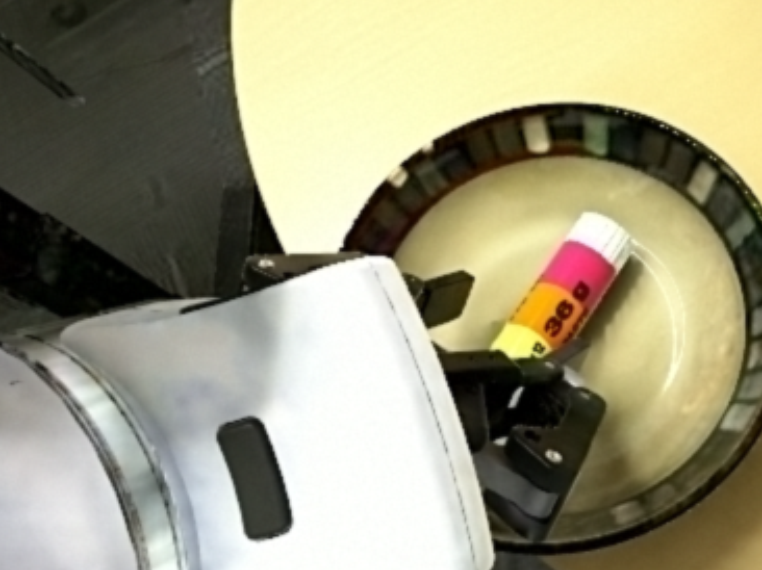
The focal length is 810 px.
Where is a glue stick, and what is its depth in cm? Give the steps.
Pixel: (581, 248)
Edge pixels: (539, 276), (590, 312)
Size in the image = sqrt((590 - 539)^2 + (312 - 276)^2) = 62 px
Real size ≈ 2.8 cm
Depth = focal length * real size / size in the image = 810 * 2.8 / 62 = 36.6 cm
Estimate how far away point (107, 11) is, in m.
1.692
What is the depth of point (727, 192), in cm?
34.8
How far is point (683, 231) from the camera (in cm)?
37.4
